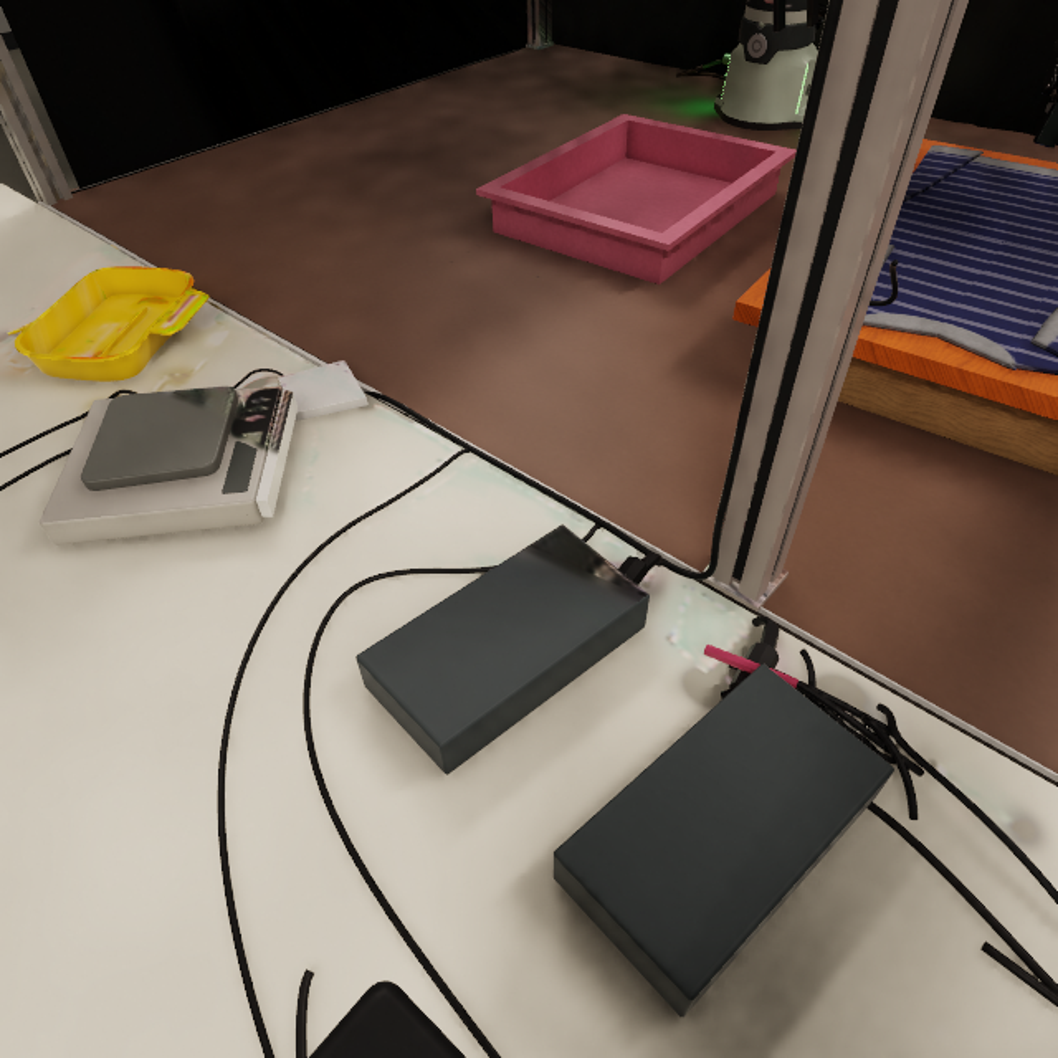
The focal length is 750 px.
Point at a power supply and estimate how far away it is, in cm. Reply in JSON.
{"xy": [475, 633], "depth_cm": 51.4}
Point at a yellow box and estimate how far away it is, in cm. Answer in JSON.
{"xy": [38, 341], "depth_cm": 83.2}
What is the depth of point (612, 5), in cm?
160.2
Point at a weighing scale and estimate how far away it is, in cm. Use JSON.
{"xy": [237, 486], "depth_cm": 63.7}
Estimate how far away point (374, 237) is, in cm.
104.3
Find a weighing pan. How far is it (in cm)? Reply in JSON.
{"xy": [146, 440], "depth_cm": 66.6}
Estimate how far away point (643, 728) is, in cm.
50.6
